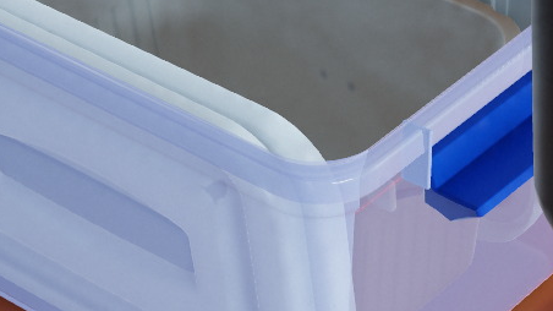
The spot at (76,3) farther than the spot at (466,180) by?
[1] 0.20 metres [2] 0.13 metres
1
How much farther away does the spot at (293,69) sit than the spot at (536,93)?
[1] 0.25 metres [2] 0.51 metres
2
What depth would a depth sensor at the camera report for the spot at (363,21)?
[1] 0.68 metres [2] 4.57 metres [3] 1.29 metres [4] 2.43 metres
3
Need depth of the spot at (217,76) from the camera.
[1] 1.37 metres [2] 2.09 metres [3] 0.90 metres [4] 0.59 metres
1
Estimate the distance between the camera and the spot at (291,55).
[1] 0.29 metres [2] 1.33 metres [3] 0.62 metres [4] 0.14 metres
2
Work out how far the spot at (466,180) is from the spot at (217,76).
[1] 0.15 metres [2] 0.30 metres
2
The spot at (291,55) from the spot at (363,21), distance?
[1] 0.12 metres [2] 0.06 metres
2
